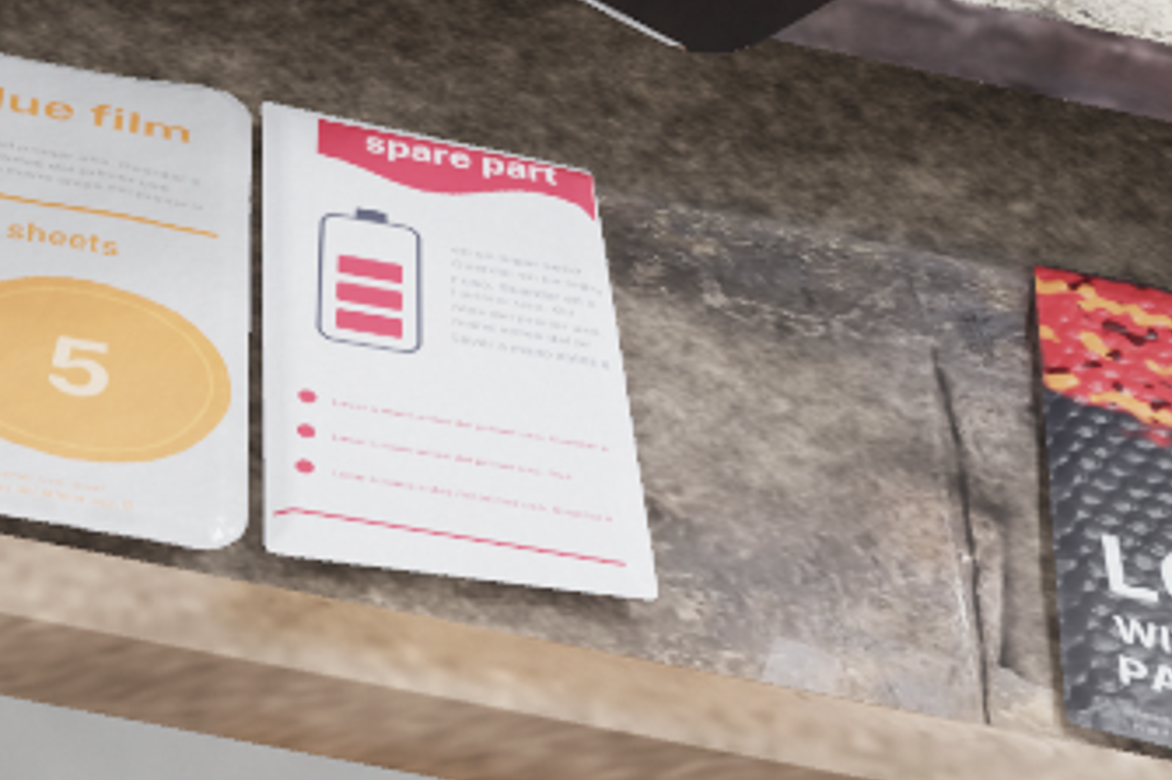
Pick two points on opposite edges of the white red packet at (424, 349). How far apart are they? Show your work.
Actual size ≈ 9.1 cm
Edge pixels: (262, 349), (618, 349)
Size in pixels = 618 − 262 = 356 px
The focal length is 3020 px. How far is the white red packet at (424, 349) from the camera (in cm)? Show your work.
Distance from the camera = focal length × actual size / size in pixels = 3020 × 9.1 / 356 = 77.2 cm
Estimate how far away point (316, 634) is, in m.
0.663
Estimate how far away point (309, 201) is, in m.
0.770
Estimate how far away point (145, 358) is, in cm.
71.3
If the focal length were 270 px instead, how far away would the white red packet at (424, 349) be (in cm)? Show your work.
Distance from the camera = focal length × actual size / size in pixels = 270 × 9.1 / 356 = 6.9 cm
